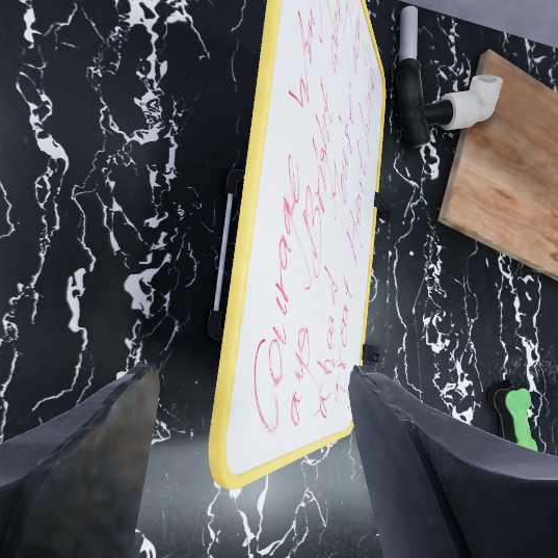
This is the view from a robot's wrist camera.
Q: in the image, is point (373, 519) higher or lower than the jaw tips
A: Point (373, 519) is lower in the image.
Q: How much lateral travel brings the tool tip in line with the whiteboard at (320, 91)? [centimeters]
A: 4.4 centimeters to the right, more or less.
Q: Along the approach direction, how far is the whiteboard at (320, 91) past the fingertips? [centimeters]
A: 20.3 centimeters in the pointing direction.
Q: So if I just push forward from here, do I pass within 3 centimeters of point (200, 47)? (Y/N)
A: N
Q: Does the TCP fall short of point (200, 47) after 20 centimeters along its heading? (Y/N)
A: Y
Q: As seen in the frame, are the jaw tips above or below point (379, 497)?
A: In the frame, the jaw tips are above point (379, 497).
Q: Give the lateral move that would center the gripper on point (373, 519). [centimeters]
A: Maybe 11.5 centimeters to the right.
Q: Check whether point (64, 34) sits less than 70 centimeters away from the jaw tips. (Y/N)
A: Y
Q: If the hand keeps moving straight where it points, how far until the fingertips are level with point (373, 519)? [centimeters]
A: 7.2 centimeters more.
